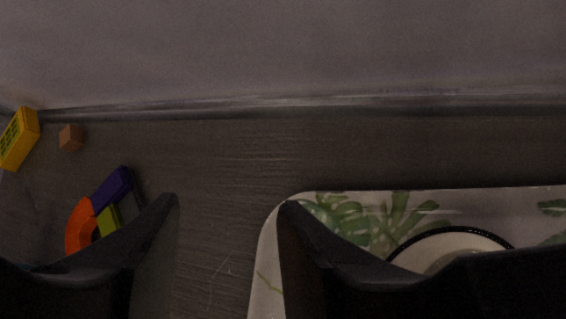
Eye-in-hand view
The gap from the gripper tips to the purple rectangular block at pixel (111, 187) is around 365 millimeters.
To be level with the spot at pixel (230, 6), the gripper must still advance 178 millimeters.
